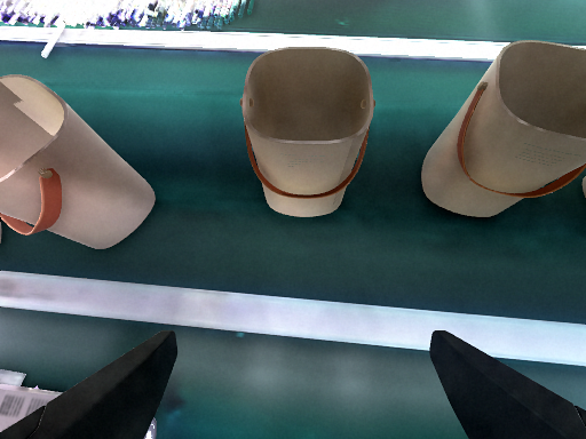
How far off is the spot at pixel (538, 62) from whoever took this picture (cm)? Answer: That's 24.4 cm.
Farther one, the thin white cylinder at (61, 29) or the beige container at (78, 192)? Answer: The thin white cylinder is the farther one.
farther from camera: the spot at pixel (213, 13) or the spot at pixel (491, 151)? Answer: The spot at pixel (213, 13) sits farther back.
Guess how far the spot at pixel (346, 56) is from the lens. (Unit: cm) Answer: Roughly 23.2 cm from the viewpoint.
Looking at this photo, is the spot at pixel (219, 17) farther from the camera than the spot at pixel (333, 114)? Yes or no? Answer: yes
Please estimate how far the thin white cylinder at (61, 29) lies from the beige container at (78, 192). (Unit: cm) Answer: That's roughly 42.1 cm.
